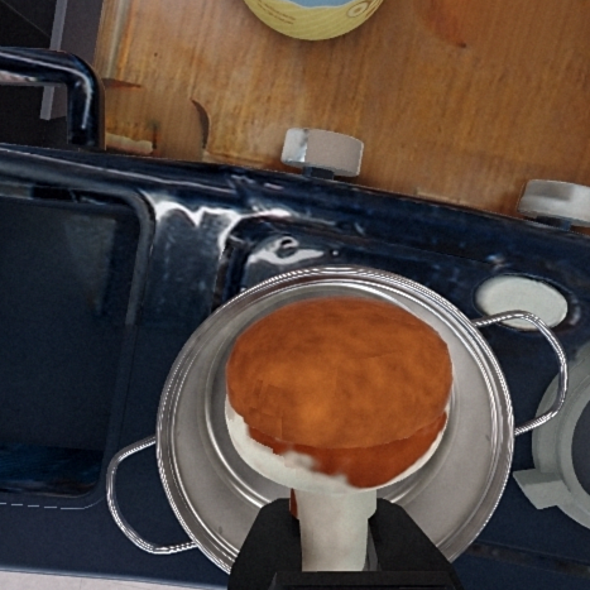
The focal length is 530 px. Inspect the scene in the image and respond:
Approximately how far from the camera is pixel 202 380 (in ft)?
0.570

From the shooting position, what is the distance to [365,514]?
13.5 centimetres

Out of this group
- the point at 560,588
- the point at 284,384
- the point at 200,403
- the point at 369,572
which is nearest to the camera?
the point at 369,572

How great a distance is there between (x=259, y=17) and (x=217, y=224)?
0.088 metres

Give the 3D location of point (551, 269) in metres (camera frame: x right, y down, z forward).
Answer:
(0.088, -0.009, 0.182)

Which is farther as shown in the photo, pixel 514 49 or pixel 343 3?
pixel 514 49

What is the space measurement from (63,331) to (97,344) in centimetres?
1.4

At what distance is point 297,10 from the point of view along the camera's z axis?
181mm

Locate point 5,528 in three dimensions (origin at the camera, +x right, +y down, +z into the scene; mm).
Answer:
(-106, 85, 192)

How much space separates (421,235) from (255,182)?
0.194ft

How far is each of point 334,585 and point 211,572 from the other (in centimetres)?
13.6

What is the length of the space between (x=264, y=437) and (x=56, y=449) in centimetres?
14.8

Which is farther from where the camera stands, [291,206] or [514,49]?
[514,49]

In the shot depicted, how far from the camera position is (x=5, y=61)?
168mm

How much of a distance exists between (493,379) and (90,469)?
157 millimetres

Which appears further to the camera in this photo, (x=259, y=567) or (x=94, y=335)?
(x=94, y=335)

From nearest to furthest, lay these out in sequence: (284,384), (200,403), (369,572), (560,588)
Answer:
(369,572), (284,384), (200,403), (560,588)

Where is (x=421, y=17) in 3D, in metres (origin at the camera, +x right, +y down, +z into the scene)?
(0.050, -0.110, 0.211)

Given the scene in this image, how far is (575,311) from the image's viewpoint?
0.618 ft

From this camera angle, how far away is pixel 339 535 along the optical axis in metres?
0.133

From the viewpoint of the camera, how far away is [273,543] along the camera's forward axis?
4.87 inches

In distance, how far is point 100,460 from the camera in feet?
0.711

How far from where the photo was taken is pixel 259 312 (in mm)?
172
